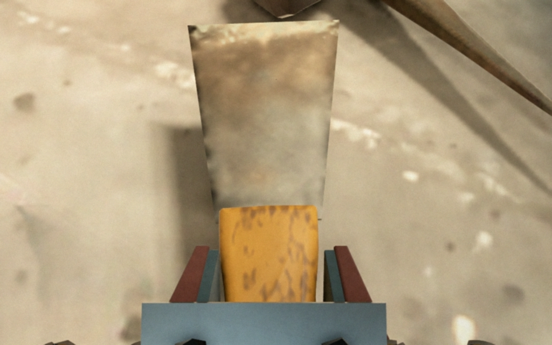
The sledgehammer at [438, 20] has a depth from the camera of 28.9cm.
Between the point at [108, 40] and the metal scraper at [270, 153], the one that comes first in depth is the metal scraper at [270, 153].
From the lens, the point at [491, 323] is about 24.8cm away.
Measured from the camera, the closer of the point at [186, 318] and the point at [24, 93] is the point at [186, 318].
The camera sees the point at [192, 166] at a depth of 28.4cm.
